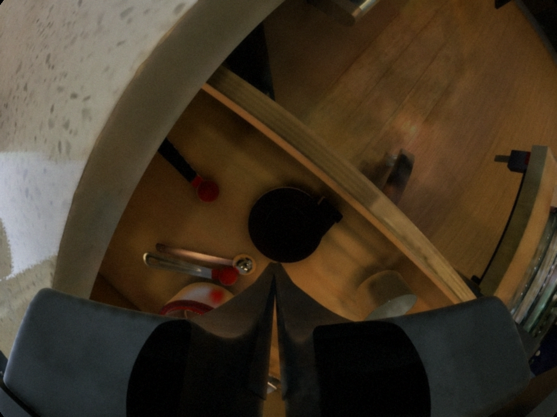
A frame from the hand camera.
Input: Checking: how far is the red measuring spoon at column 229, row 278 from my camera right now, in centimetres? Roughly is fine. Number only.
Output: 20
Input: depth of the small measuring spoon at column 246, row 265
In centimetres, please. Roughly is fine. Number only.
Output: 20
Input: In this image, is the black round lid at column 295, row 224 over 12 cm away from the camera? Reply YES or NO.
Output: YES
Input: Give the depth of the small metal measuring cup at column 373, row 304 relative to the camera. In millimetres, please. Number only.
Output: 170
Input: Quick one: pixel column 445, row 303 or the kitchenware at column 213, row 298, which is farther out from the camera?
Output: pixel column 445, row 303
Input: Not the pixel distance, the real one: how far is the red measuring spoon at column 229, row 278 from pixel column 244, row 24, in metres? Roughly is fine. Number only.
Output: 0.19
